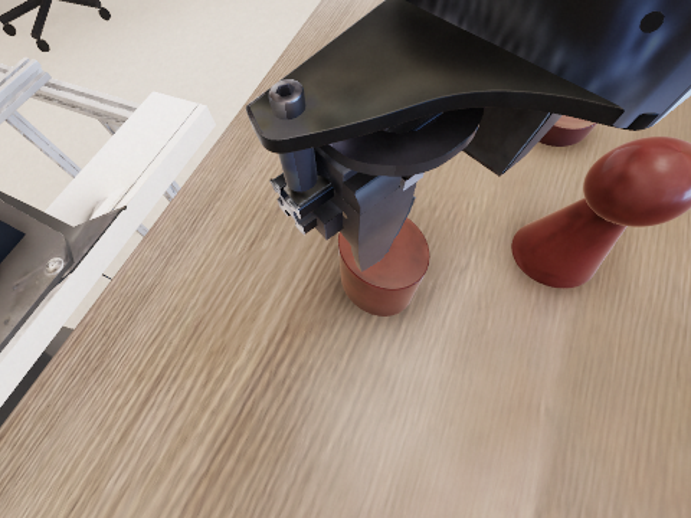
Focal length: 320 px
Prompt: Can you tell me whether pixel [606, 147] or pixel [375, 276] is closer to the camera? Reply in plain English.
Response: I'd say pixel [375, 276].

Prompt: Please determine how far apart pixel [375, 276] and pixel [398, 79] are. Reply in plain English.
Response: Approximately 90 millimeters.

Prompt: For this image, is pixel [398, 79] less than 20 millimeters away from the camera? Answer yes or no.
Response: no

